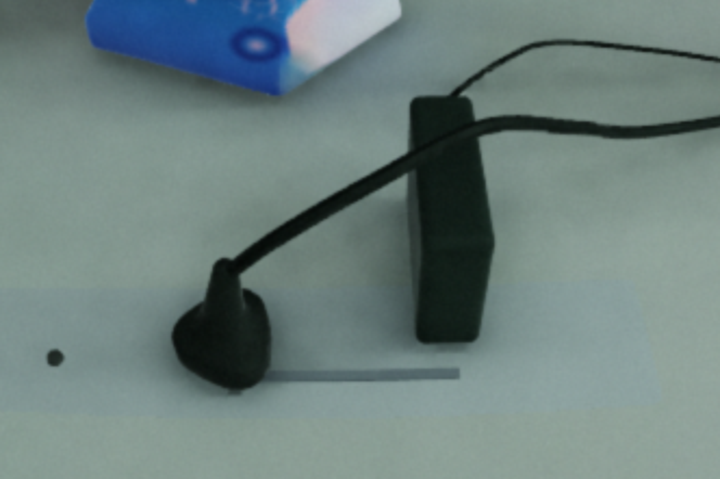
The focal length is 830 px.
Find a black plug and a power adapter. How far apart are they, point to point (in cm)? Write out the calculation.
Black plug: pixel (220, 326), depth ≈ 27.9 cm
Power adapter: pixel (439, 196), depth ≈ 27.2 cm
Difference across the image ≈ 8.6 cm
Depth difference = 27.9 − 27.2 = 0.7 cm
Straight-line distance = √(difference across the image² + depth difference²) = √(8.6² + 0.7²) = 8.6 cm
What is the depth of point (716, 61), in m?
0.40
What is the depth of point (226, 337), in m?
0.28
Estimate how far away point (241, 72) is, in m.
0.39
